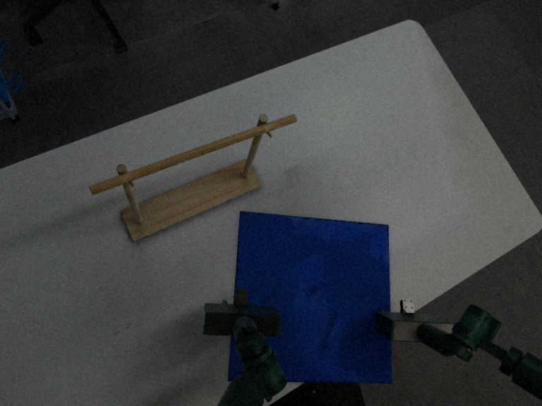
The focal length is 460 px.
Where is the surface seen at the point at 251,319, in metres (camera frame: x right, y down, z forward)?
(-0.036, 0.222, 0.886)

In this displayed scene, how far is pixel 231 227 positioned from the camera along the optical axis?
1.16m

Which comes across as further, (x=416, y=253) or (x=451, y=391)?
(x=451, y=391)

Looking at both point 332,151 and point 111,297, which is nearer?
point 111,297

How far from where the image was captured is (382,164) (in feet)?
4.20

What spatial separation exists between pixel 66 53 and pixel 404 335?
5.848ft

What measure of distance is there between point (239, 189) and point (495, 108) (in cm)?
175.4

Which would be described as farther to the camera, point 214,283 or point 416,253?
point 416,253

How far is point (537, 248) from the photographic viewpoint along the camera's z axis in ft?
7.06

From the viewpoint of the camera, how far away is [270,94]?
1277mm

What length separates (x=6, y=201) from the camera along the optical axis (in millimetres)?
1082

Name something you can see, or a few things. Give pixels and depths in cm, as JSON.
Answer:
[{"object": "light wooden rack", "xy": [157, 215], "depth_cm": 111.9}, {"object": "wooden rod", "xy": [167, 161], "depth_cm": 77.8}]

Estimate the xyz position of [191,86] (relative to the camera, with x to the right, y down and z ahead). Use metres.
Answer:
(-0.347, -0.513, 2.060)

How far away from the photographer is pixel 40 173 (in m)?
1.11

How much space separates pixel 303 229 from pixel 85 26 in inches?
58.47

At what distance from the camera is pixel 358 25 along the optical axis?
231.5cm

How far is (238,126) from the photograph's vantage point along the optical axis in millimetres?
1233

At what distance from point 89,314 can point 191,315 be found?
219mm
